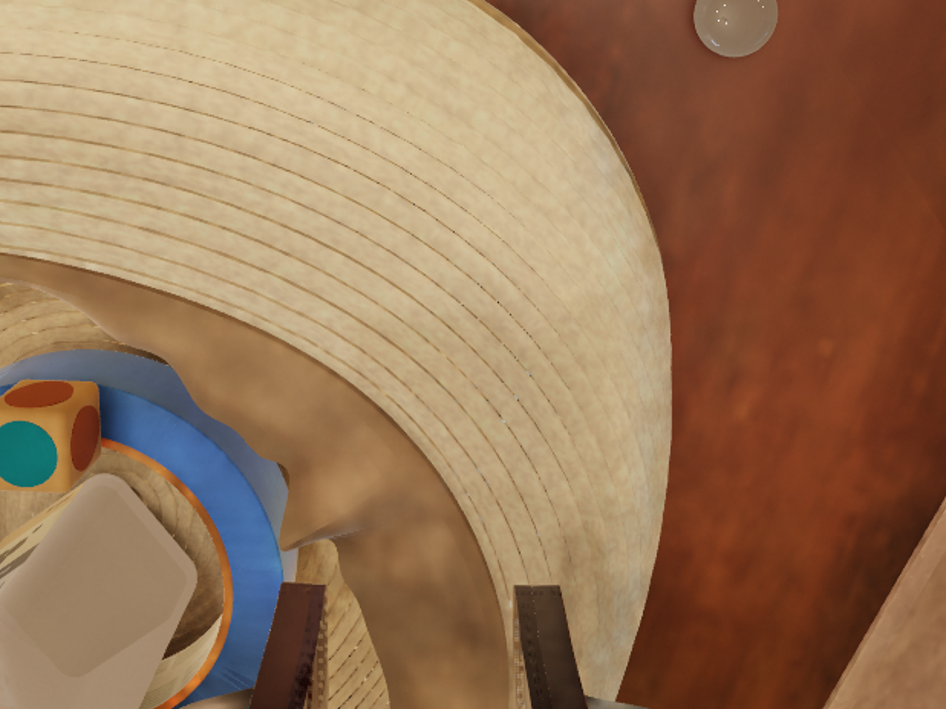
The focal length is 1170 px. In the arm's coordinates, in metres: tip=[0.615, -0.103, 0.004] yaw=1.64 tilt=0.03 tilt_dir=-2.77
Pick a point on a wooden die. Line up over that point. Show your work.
Wooden die: pixel (42, 447)
Spot straight below the gripper: (429, 471)
Gap right in the picture ≈ -0.087 m
Gap up in the picture ≈ -0.004 m
Picture right, in the arm's axes = (cos(yaw), sin(yaw)) = (cos(1.64), sin(1.64)) = (-0.069, 0.998)
Picture up, in the arm's axes = (-sin(yaw), cos(yaw)) = (-0.998, -0.069)
Move = gap right * picture right + gap up * picture up = -0.087 * (-0.069, 0.998) + (-0.004) * (-0.998, -0.069) = (0.010, -0.087) m
Goal = tip + move = (0.615, -0.103) + (0.010, -0.087) = (0.625, -0.190) m
Length of the move = sqrt(0.010^2 + (-0.087)^2) = 0.088 m
Already lined up (within 0.02 m)? 0.088 >= 0.02, so no
